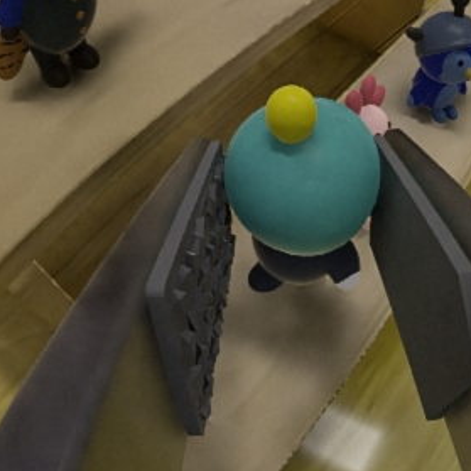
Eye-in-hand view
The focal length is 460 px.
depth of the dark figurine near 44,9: 8 cm.
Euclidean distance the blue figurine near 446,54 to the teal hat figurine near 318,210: 11 cm.
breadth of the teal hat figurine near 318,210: 3 cm.
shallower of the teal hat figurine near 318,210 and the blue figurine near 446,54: The teal hat figurine.
